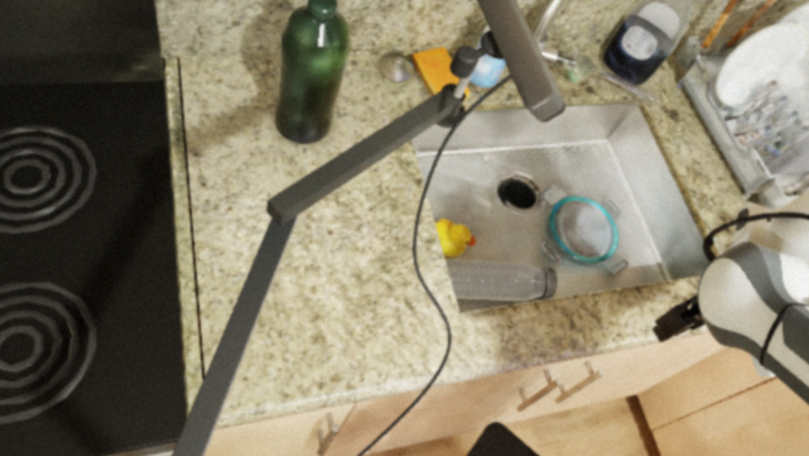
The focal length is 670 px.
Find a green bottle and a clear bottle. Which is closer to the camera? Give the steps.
Green bottle: pixel (301, 68), depth ≈ 96.2 cm
Clear bottle: pixel (513, 281), depth ≈ 118.9 cm
Comparison: 96.2 < 118.9
Closer to the camera: green bottle
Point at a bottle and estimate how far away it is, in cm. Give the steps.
Position in the image: (664, 10)
Opposite edges: (628, 14), (676, 46)
Apparent size = √((676 - 628)² + (46 - 14)²) = 58 px
Actual size ≈ 11.0 cm
Depth = focal length · actual size / apparent size = 670 · 11.0 / 58 = 127.1 cm
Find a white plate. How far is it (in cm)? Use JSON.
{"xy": [771, 53], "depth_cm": 131.3}
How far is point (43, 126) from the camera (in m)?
0.997
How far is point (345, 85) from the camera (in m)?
1.211
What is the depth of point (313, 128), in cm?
108.7
